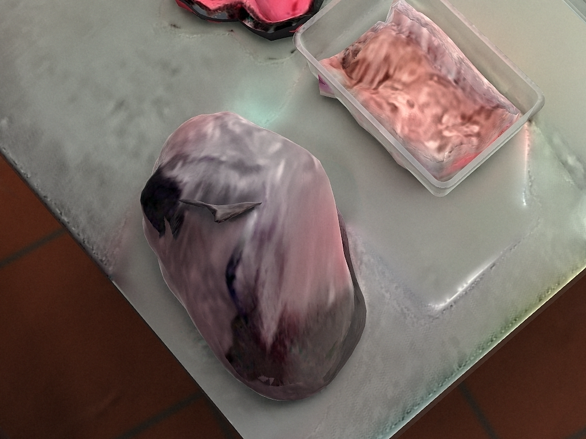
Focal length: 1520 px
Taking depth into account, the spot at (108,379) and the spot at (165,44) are 0.79 metres apart.
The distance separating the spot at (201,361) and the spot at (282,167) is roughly 0.18 metres.
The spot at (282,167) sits 1.21 metres from the camera.
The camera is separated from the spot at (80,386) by 2.05 metres.
